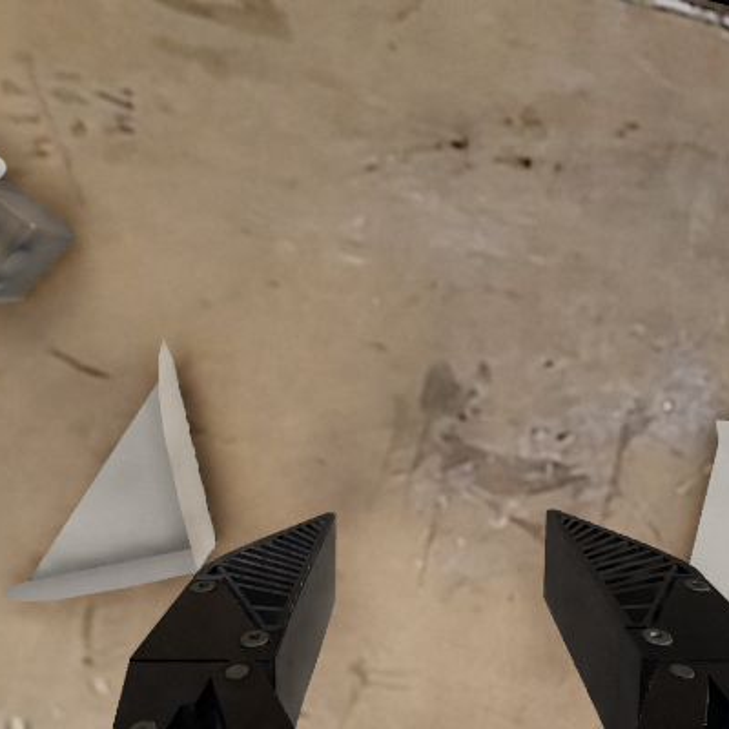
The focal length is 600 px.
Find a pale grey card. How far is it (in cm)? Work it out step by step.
Position in the image: (168, 529)
Endpoints: (96, 476), (211, 550)
Apparent size = sqrt((211 - 96)**2 + (550 - 476)**2) = 137 px
True size ~ 4.4 cm
Distance from the camera = focal length * true size / apparent size = 600 * 4.4 / 137 = 19.3 cm
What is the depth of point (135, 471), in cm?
19.3
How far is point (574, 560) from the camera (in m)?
0.141
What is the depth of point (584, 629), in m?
0.134
